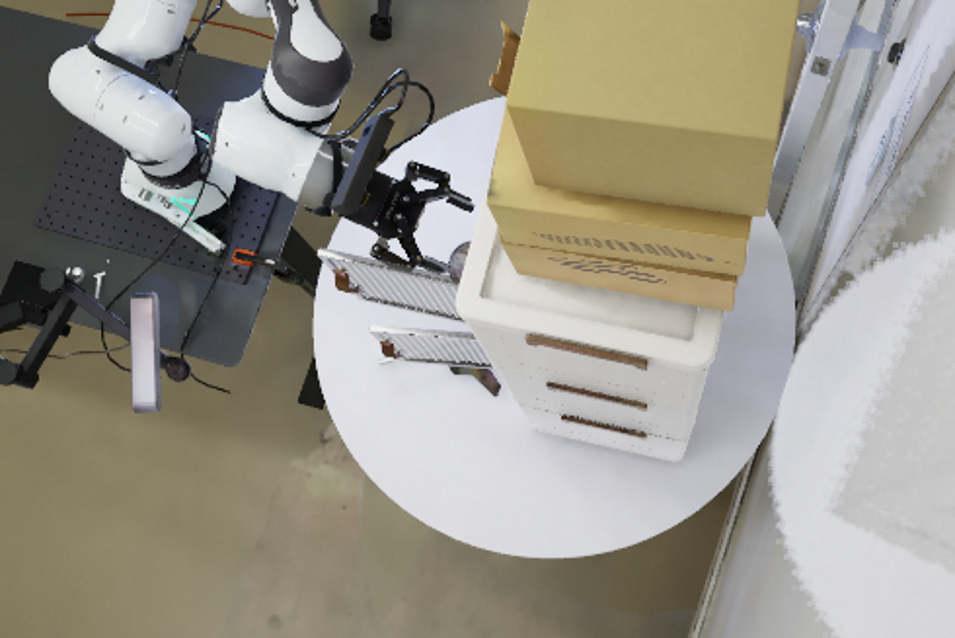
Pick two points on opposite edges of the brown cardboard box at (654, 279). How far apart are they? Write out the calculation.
Real span ≈ 24.5 cm
Opposite edges: (506, 254), (736, 294)
Span in the image = √((736 − 506)² + (294 − 254)²) = 233 px
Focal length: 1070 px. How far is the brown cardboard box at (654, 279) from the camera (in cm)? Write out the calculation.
Depth = focal length × real span ÷ span in the image = 1070 × 24.5 ÷ 233 = 112.5 cm
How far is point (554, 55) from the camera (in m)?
0.854
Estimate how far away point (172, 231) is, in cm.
208.8
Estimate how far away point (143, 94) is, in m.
1.708
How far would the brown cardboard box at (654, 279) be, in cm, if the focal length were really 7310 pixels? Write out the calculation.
Depth = focal length × real span ÷ span in the image = 7310 × 24.5 ÷ 233 = 768.6 cm
